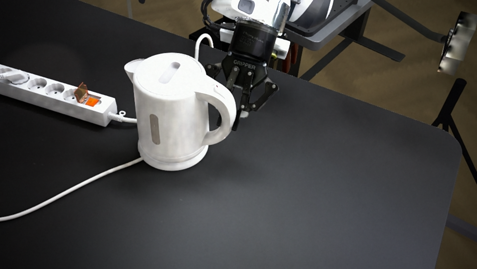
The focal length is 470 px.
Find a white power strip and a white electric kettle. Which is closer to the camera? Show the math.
White power strip: at (99, 109), depth ≈ 91.1 cm
White electric kettle: at (164, 113), depth ≈ 76.3 cm
Compare the depths: 76.3 < 91.1
Closer to the camera: white electric kettle
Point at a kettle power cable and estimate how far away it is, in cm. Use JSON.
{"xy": [123, 166], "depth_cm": 86.1}
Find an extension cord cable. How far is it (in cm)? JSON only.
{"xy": [210, 41], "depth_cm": 123.2}
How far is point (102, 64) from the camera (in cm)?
107.2
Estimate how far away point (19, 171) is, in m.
0.85
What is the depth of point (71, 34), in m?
1.15
